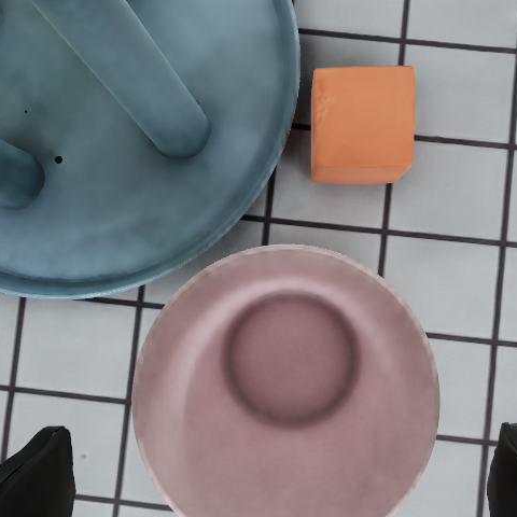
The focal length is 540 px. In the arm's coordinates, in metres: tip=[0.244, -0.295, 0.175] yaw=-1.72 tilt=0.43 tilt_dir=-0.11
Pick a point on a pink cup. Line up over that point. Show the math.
Pink cup: at (330, 352)
Going straight down, the gripper lands at: (293, 391)
Offset right in the image ≈ 0.014 m
Offset up in the image ≈ 0.014 m
Image right, in the arm's axes = (cos(yaw), sin(yaw)) = (cos(-1.72), sin(-1.72)) = (-0.149, -0.989)
Image up, in the arm's axes = (-sin(yaw), cos(yaw)) = (0.989, -0.149)
Move = offset right × image right + offset up × image up = 0.014 × (-0.149, -0.989) + 0.014 × (0.989, -0.149) = (0.012, -0.016) m
Target = tip + move = (0.244, -0.295) + (0.012, -0.016) = (0.256, -0.311) m
Distance to move = √(0.012² + (-0.016)²) = 0.02000 m
Lined up already (within 0.02 m)? 0.02000 ≥ 0.02, so no
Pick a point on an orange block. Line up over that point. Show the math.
Orange block: at (381, 103)
Going straight down, the gripper lands at: (293, 391)
Offset right in the image ≈ 0.030 m
Offset up in the image ≈ 0.102 m
Image right, in the arm's axes = (cos(yaw), sin(yaw)) = (cos(-1.72), sin(-1.72)) = (-0.149, -0.989)
Image up, in the arm's axes = (-sin(yaw), cos(yaw)) = (0.989, -0.149)
Move = offset right × image right + offset up × image up = 0.030 × (-0.149, -0.989) + 0.102 × (0.989, -0.149) = (0.096, -0.045) m
Target = tip + move = (0.244, -0.295) + (0.096, -0.045) = (0.340, -0.340) m
Distance to move = √(0.096² + (-0.045)²) = 0.106 m
Lined up already (within 0.02 m)? 0.106 ≥ 0.02, so no
